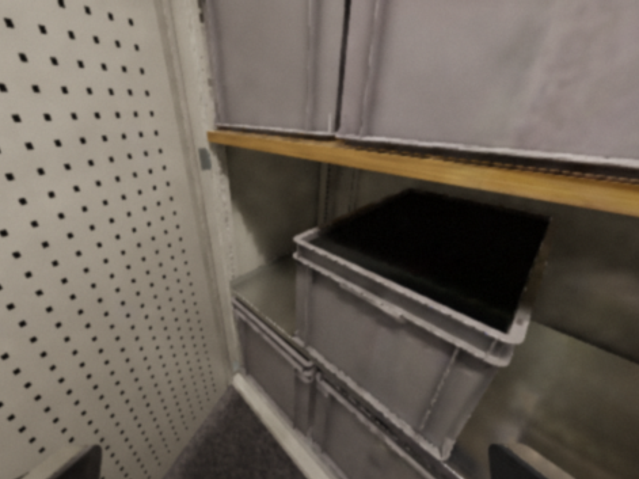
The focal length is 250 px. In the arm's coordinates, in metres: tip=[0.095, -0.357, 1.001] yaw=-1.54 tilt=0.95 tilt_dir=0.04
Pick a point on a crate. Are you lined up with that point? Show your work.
Crate: pixel (392, 304)
Spot straight below the gripper: below the picture
Error right in the picture ≈ 0.179 m
Error up in the picture ≈ 0.298 m
Picture right, in the arm's axes = (cos(yaw), sin(yaw)) = (cos(-1.54), sin(-1.54)) = (0.031, -1.000)
Picture up, in the arm's axes = (-sin(yaw), cos(yaw)) = (1.000, 0.031)
Move = error right · picture right + error up · picture up = 0.179 · (0.031, -1.000) + 0.298 · (1.000, 0.031) = (0.304, -0.170) m
New position = tip + move = (0.095, -0.357) + (0.304, -0.170) = (0.399, -0.527) m
Length of the move = √(0.304² + (-0.170)²) = 0.348 m
Lined up (within 0.02 m)? 0.348 ≥ 0.02, so no
